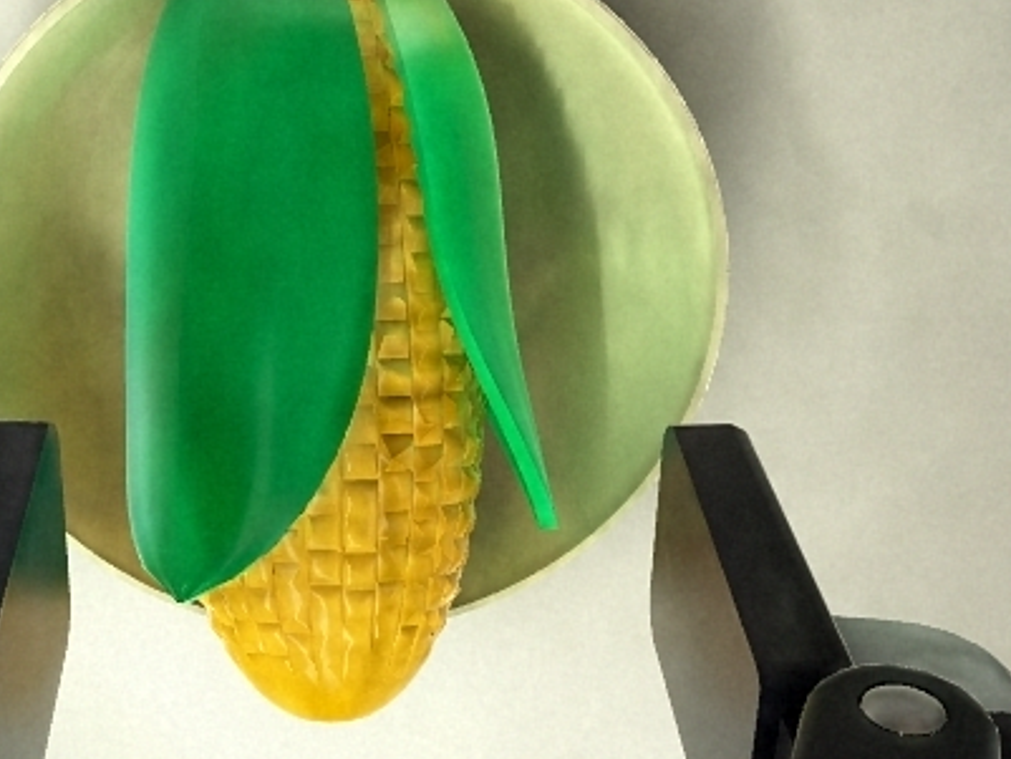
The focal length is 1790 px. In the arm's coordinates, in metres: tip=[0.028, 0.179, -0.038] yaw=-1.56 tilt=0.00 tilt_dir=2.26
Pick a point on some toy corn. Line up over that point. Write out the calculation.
Toy corn: pixel (323, 326)
Spot straight below the gripper: (355, 407)
Error right in the picture ≈ -0.004 m
Error up in the picture ≈ 0.009 m
Picture right, in the arm's axes = (cos(yaw), sin(yaw)) = (cos(-1.56), sin(-1.56)) = (0.011, -1.000)
Picture up, in the arm's axes = (-sin(yaw), cos(yaw)) = (1.000, 0.011)
Move = error right × picture right + error up × picture up = -0.004 × (0.011, -1.000) + 0.009 × (1.000, 0.011) = (0.009, 0.004) m
Target = tip + move = (0.028, 0.179) + (0.009, 0.004) = (0.037, 0.183) m
Distance to move = √(0.009² + 0.004²) = 0.010 m
Lined up before the move (within 0.02 m)? 0.010 < 0.02, so yes
